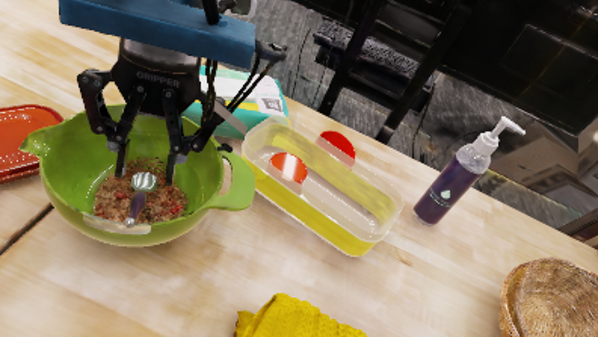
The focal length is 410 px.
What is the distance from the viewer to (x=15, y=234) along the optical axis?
45.1cm

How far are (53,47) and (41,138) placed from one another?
0.990ft

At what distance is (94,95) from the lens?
15.53 inches

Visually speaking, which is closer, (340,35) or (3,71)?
(3,71)

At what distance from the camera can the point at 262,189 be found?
0.585 meters

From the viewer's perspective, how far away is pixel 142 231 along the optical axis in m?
0.409

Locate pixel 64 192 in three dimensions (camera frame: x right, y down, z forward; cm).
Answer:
(-26.3, 2.7, 46.6)

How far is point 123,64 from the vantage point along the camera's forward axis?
1.277 ft

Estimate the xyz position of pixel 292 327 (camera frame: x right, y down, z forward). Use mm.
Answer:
(-7, 163, 418)

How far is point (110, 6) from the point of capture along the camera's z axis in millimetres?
290

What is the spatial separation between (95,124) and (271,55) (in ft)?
0.644

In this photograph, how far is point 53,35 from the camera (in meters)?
0.699

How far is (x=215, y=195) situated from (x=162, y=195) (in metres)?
0.106

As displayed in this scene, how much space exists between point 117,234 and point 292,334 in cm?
20.1

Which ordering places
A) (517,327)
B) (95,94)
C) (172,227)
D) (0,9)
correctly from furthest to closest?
1. (0,9)
2. (517,327)
3. (172,227)
4. (95,94)

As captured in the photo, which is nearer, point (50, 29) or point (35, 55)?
point (35, 55)

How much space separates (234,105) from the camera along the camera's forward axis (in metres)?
0.451
